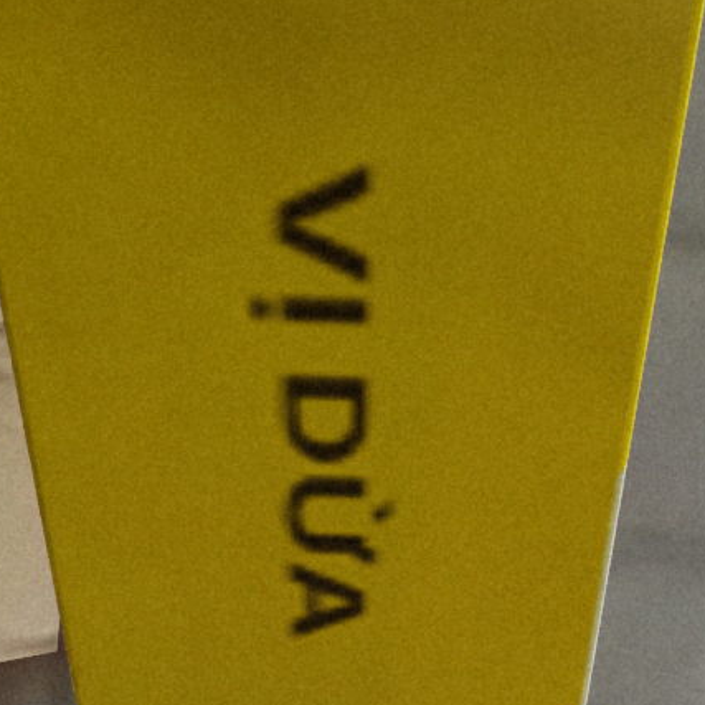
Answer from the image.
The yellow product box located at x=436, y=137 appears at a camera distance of 13.7 cm.
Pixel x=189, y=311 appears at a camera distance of 15.1 cm.
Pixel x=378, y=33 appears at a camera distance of 13.1 cm.
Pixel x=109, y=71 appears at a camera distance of 13.4 cm.
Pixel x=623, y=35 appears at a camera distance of 13.0 cm.
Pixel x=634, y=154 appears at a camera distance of 13.7 cm.
